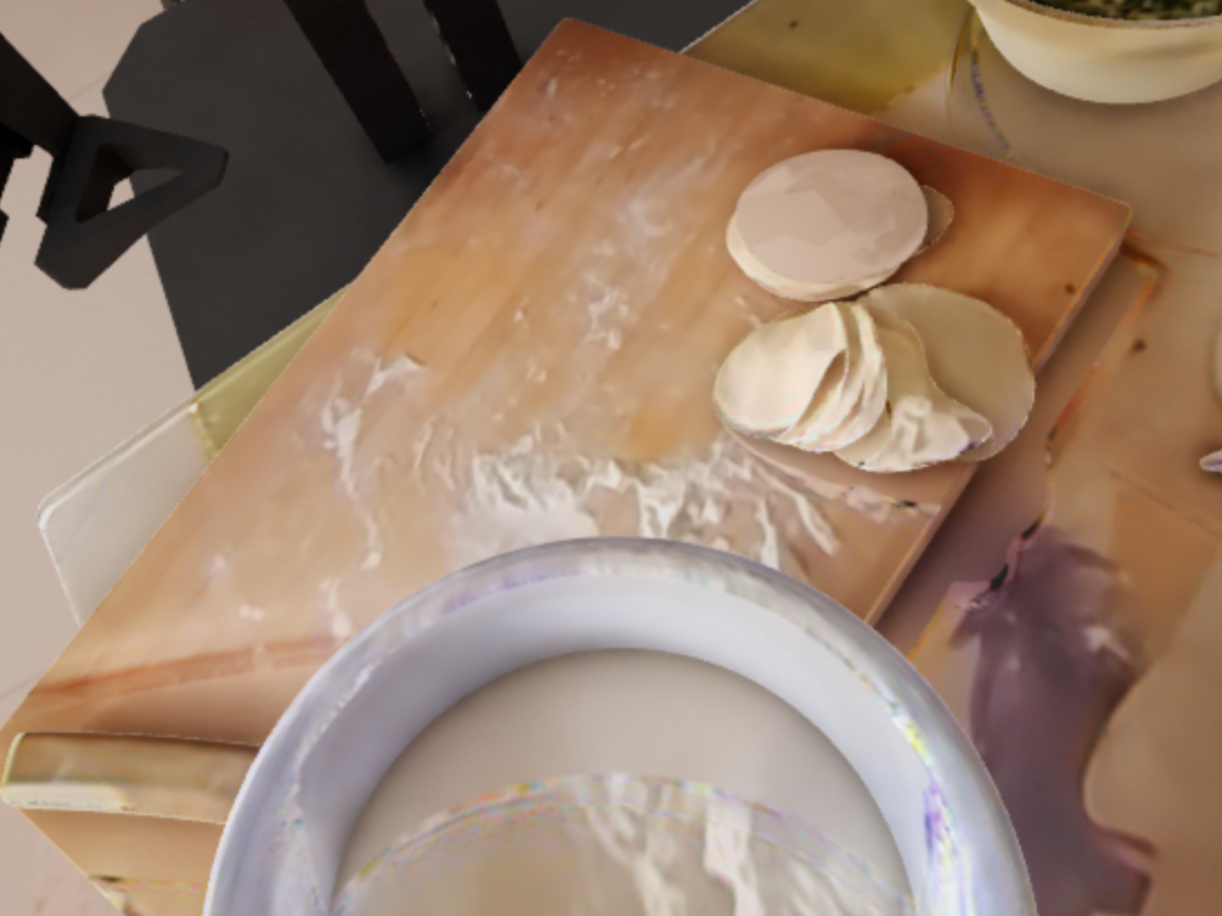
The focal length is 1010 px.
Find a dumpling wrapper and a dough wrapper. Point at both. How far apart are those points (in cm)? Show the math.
Dumpling wrapper: at (805, 237), depth ≈ 44.1 cm
Dough wrapper: at (774, 369), depth ≈ 41.6 cm
Difference in the image plane ≈ 6.5 cm
Depth difference = 44.1 − 41.6 = 2.5 cm
Distance = √(difference in the image plane² + depth difference²) = √(6.5² + 2.5²) = 7.0 cm
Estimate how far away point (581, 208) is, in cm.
48.7
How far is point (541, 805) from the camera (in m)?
0.342
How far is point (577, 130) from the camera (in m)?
0.505
